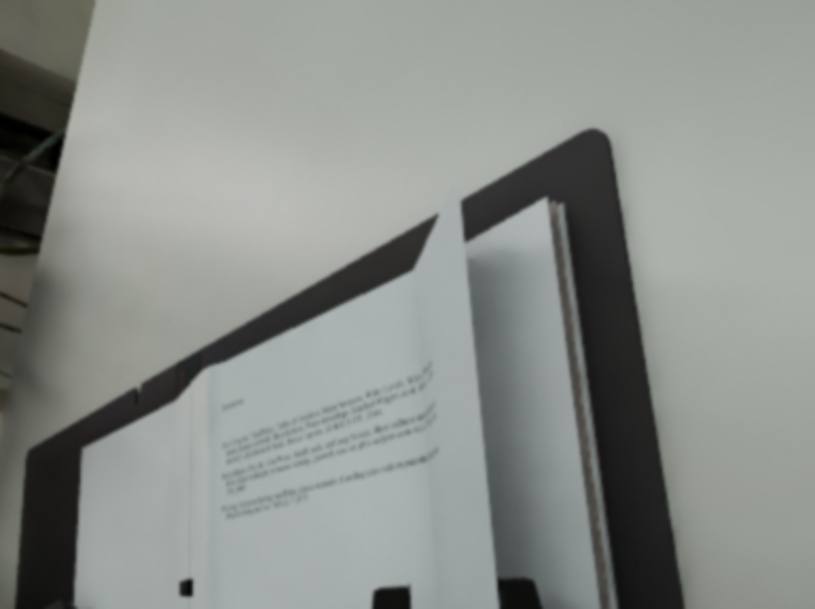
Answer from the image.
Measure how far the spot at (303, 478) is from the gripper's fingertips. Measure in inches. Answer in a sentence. Measured at the fingertips, my distance to the spot at (303, 478) is 4.4 inches.
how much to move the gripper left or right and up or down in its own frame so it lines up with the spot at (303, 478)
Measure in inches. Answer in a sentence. The in-plane displacement from the gripper axis to the spot at (303, 478) amounts to 2.0 inches to the left and 0.9 inches down.
